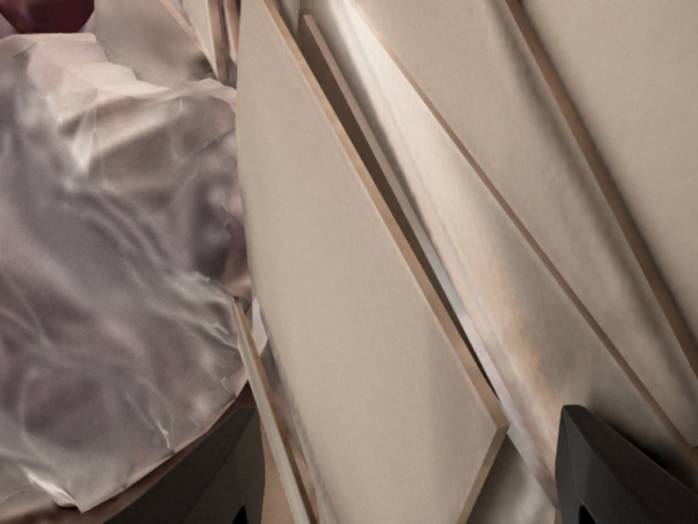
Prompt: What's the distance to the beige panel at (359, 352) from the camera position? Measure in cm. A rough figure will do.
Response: 17

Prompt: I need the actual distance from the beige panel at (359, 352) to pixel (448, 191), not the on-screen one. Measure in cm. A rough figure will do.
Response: 5

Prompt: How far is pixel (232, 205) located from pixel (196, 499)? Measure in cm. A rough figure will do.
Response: 22

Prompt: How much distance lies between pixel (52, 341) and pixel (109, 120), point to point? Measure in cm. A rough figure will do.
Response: 10

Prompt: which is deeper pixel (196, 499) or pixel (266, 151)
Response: pixel (266, 151)

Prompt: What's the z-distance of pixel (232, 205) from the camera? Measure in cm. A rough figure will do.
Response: 30

